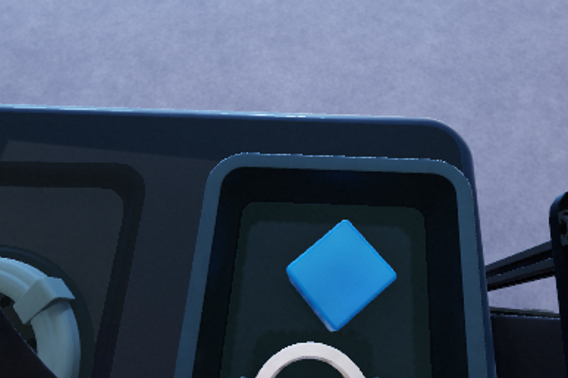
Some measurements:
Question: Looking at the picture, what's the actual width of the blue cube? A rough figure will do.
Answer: 3 cm

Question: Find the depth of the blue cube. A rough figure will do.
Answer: 13 cm

